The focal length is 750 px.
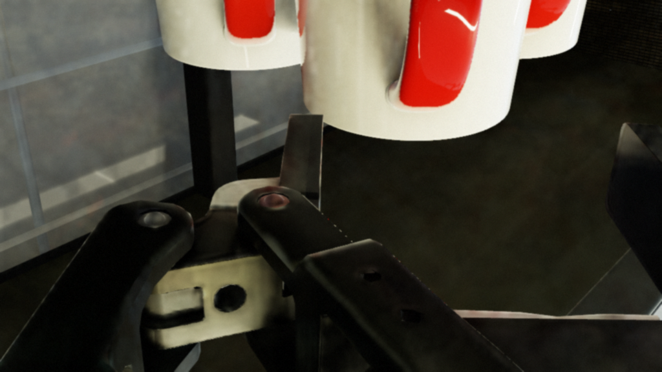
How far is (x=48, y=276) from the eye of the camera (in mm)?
492

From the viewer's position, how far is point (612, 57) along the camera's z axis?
0.89 metres

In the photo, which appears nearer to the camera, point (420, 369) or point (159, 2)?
point (420, 369)

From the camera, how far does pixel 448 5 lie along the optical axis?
6.69 inches

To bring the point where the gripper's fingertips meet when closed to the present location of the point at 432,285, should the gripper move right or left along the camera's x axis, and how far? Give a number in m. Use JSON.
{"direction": "right", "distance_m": 0.036}

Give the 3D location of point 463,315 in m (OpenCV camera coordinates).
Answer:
(0.018, 0.018, 0.101)

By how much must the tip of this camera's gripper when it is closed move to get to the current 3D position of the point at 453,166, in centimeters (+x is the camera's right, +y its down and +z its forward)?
(7.5, -0.8, 46.7)

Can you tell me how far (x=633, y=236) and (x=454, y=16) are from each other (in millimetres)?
62

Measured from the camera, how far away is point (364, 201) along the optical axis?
58.3 centimetres

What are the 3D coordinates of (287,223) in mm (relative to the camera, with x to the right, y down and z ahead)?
(-7, 6, 113)

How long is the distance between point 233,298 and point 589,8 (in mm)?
868

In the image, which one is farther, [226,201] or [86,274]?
[226,201]

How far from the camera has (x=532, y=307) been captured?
464mm

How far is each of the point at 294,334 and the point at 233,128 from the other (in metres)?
0.46

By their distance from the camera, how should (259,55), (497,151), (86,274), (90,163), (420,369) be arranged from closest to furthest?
(420,369), (86,274), (259,55), (90,163), (497,151)

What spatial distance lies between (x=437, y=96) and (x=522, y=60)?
73.3 cm

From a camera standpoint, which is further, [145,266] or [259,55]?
[259,55]

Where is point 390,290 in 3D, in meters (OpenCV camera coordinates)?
(0.007, 0.013, 0.092)

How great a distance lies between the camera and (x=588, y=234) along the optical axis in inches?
21.33

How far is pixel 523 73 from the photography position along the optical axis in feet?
2.79

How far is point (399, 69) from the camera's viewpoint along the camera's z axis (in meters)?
0.22

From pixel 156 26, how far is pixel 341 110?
0.32 m

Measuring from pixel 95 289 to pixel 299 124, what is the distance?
6.6 centimetres

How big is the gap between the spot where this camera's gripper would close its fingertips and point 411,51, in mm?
28

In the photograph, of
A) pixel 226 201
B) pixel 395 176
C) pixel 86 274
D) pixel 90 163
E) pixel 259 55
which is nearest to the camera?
pixel 86 274

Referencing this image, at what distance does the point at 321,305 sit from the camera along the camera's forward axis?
0.10 metres

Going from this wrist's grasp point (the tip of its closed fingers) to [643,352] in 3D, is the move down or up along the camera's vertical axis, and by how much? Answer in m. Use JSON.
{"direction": "down", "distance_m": 0.030}
